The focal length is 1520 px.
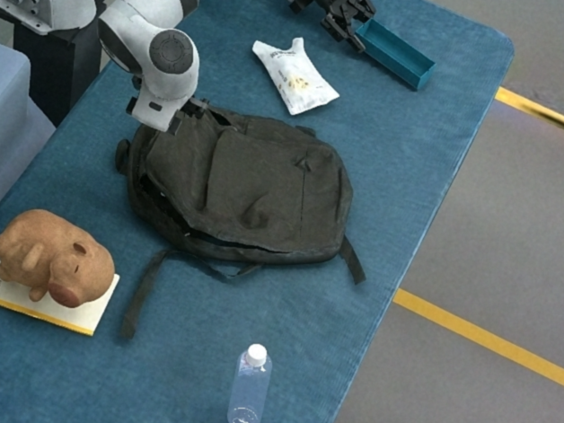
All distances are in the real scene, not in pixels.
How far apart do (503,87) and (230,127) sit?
161.3 centimetres

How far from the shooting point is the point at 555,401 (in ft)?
12.033

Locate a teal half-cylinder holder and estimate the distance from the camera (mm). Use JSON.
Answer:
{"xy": [415, 75], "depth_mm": 3108}

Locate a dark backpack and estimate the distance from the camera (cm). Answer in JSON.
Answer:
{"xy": [206, 174], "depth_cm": 283.2}

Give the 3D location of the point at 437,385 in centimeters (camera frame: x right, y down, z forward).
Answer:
(37.1, 41.5, 364.1)

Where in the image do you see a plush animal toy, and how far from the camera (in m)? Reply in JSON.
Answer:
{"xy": [81, 265], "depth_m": 2.528}

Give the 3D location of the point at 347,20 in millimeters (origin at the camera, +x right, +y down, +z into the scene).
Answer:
(134, -394, 3140)

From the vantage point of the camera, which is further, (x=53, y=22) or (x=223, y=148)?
(x=53, y=22)

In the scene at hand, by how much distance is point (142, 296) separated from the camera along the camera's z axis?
267.1 cm

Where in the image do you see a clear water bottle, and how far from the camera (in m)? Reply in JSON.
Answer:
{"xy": [257, 380], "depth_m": 2.443}

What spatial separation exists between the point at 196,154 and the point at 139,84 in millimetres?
264

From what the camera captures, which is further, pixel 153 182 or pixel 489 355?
pixel 489 355

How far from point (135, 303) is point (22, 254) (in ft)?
0.729

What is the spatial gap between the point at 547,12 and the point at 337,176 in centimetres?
190.7

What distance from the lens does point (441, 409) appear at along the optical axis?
359.9 cm

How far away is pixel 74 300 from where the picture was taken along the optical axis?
2.541m

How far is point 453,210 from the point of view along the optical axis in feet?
13.164

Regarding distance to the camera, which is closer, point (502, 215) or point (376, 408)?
point (376, 408)

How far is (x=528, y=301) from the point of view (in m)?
3.855

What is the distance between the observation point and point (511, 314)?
12.526 ft

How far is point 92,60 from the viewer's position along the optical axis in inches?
127.34
